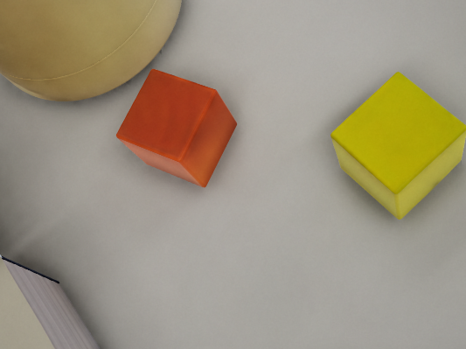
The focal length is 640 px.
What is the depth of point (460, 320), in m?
0.206
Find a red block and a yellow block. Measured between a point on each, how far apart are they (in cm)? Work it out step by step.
Red block: at (183, 112), depth ≈ 22.6 cm
Yellow block: at (398, 137), depth ≈ 19.9 cm
Gap in the image plane ≈ 7.0 cm
Depth gap = 22.6 - 19.9 = 2.7 cm
Total distance = sqrt(gap in the image plane^2 + depth gap^2) = sqrt(7.0^2 + 2.7^2) = 7.5 cm
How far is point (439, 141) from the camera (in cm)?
19.5
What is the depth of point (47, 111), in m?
0.281
